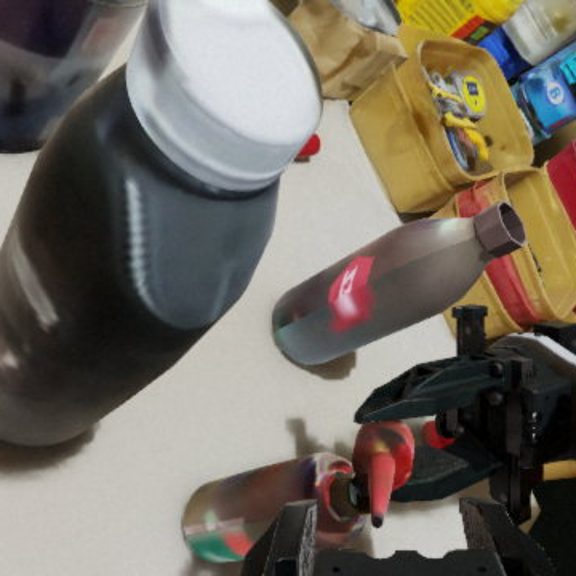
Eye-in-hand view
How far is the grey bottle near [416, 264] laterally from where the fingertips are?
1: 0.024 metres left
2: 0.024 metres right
2: 0.024 metres right
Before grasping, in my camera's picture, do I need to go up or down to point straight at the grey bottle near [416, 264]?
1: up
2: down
1: up
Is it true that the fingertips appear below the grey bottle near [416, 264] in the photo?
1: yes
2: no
1: yes
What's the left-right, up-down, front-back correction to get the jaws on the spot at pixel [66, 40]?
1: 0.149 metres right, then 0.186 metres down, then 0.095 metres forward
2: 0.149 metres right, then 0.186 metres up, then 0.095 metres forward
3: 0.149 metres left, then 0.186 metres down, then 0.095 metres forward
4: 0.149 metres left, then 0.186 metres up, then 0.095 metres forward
4: 0.149 metres left, then 0.186 metres up, then 0.095 metres forward
